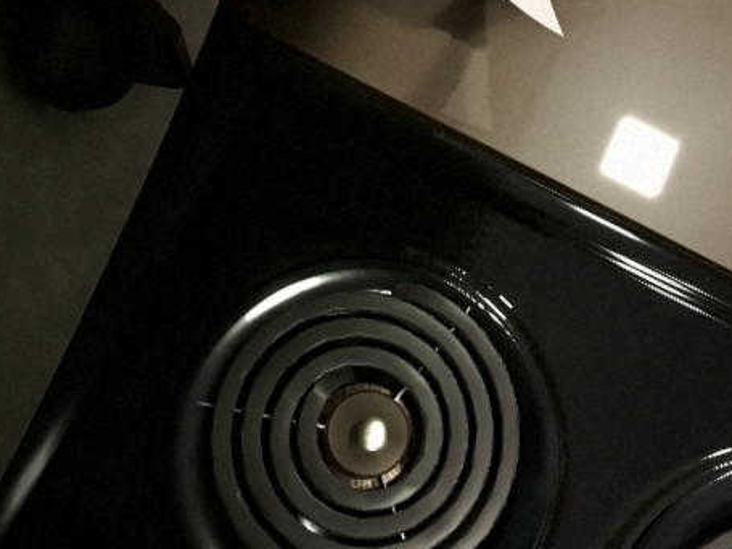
How far is the point at 163,68 from where the picture was taken?
Answer: approx. 29.0 cm
Which of the point at 324,52 and the dark rounded knob at 115,28 is at the front, depth-wise?
Answer: the dark rounded knob at 115,28
The point at 324,470 closer than the point at 530,31? Answer yes or no.
Answer: yes
How far does the point at 166,234 lie from the point of view of this shot?
Answer: approx. 48.3 cm
If I'm looking through this camera, how far away is the point at 222,543?
Answer: approx. 45.1 cm
what is distance of the point at 208,214 to the camera
Answer: approx. 49.0 cm
